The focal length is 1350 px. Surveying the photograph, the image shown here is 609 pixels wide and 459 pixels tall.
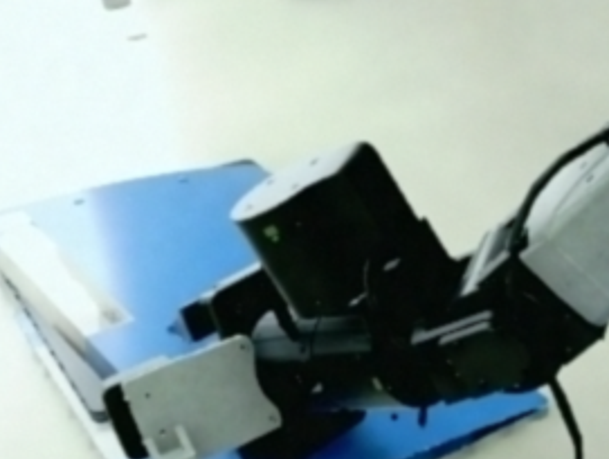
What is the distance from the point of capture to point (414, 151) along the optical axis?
1125mm

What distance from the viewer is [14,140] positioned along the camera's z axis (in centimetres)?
129.4

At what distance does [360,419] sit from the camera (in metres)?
0.746

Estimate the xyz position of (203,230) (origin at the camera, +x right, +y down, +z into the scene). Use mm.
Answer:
(-71, 1, 970)

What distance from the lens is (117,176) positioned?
118.0 cm

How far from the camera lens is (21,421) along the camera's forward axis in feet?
2.831

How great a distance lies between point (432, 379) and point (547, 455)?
0.161 m

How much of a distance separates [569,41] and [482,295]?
0.760 meters

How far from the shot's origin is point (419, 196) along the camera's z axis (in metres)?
1.049

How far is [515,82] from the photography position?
1224mm

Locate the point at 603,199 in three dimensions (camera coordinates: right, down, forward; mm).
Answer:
(124, -13, 554)

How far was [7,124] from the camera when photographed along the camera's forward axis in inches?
52.54

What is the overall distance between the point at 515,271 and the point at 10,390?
43.6 centimetres

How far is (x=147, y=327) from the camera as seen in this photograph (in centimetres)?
84.7

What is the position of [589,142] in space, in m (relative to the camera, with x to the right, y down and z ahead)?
(0.121, -0.037, 0.566)
